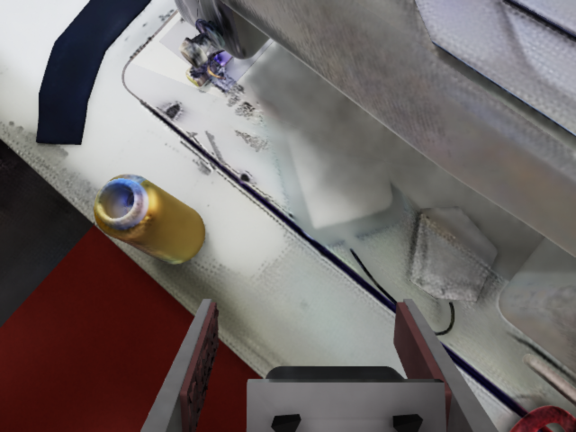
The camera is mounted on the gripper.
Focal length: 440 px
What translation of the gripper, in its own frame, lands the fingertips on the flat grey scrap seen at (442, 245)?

In the gripper's frame, the offset from the fingertips to the flat grey scrap seen at (442, 245) is 11.0 cm right, 2.7 cm down and 15.6 cm forward.

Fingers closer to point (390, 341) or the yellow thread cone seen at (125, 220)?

It's the yellow thread cone seen at (125, 220).

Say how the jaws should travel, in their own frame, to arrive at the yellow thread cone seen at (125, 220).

The fingertips will meet the yellow thread cone seen at (125, 220) after a gripper-frame move of 10.0 cm left, 1.7 cm up and 8.0 cm forward.

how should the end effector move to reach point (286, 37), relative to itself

About 0.9 cm left, 11.4 cm up and 7.4 cm forward.

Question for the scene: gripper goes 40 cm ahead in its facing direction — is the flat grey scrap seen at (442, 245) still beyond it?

Nope

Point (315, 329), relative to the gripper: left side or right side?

I'd say right.

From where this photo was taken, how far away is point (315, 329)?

33.6 cm from the camera.

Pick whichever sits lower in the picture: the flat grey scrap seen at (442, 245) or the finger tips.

In the picture, the finger tips appear lower than the flat grey scrap seen at (442, 245).

